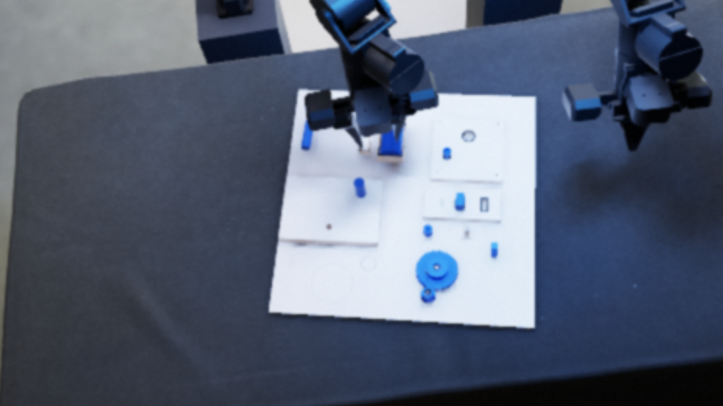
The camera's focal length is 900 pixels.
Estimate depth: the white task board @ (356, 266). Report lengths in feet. about 4.4 feet
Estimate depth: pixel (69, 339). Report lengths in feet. about 4.4 feet
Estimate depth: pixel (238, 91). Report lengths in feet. about 4.9 feet
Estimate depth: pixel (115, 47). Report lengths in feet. about 8.1 feet
